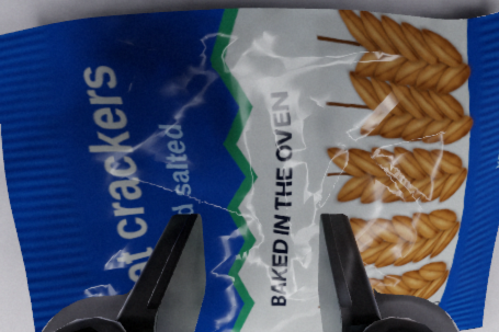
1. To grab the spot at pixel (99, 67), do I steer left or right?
Easy: left.
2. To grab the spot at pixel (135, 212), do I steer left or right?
Easy: left.
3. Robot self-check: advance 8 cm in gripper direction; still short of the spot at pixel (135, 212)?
No.
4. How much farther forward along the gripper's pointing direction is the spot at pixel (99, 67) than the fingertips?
43 mm forward.
